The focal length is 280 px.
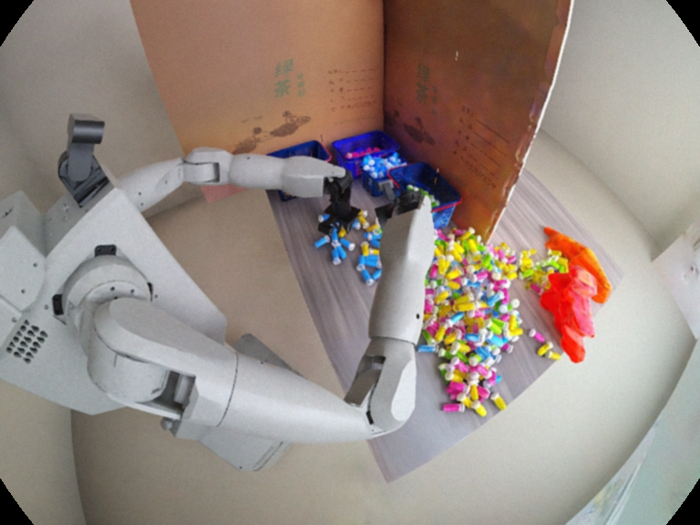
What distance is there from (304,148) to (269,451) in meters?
1.257

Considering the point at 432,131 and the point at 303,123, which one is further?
the point at 303,123

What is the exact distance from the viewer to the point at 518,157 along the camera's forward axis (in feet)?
1.990

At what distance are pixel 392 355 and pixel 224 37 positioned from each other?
104.3 centimetres

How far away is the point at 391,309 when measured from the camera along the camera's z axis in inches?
19.84

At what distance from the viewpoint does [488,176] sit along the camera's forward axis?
29.22 inches

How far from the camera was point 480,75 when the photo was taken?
0.581 m

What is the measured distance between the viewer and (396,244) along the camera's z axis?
1.861 ft

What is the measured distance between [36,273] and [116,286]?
0.417ft

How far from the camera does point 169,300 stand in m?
0.449

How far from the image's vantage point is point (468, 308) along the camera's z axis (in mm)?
695

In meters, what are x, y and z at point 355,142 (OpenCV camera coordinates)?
(0.023, -0.545, 1.210)

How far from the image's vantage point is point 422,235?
1.885ft

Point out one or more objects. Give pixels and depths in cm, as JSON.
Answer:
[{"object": "blue basket", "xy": [420, 174], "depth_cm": 104.2}]

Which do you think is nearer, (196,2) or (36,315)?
(36,315)

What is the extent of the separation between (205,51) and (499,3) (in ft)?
2.878

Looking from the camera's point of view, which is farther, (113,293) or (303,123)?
(303,123)

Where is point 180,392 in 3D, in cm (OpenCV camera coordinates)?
(-20.8, 15.9, 27.9)
